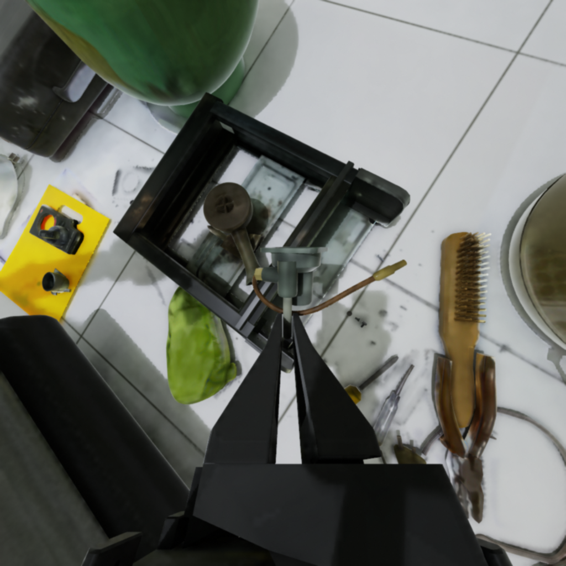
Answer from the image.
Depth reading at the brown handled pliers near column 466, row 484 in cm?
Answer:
22 cm from the camera.
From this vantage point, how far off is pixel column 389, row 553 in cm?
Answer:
4 cm or so.
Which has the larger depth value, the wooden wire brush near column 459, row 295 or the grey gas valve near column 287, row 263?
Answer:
The wooden wire brush.
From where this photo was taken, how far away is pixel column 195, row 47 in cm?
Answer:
The camera is 22 cm from pixel column 195, row 47.
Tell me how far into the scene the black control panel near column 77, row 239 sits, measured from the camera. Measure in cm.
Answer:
Approximately 36 cm.
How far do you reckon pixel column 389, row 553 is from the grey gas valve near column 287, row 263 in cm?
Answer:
roughly 10 cm
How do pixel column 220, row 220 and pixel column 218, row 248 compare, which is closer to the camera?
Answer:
That would be pixel column 220, row 220.
